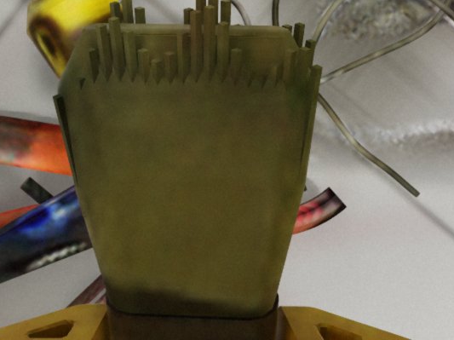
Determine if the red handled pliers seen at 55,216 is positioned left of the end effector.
yes
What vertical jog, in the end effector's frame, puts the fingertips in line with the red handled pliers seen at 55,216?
down: 6.1 cm
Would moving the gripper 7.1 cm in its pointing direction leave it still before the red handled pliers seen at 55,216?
yes
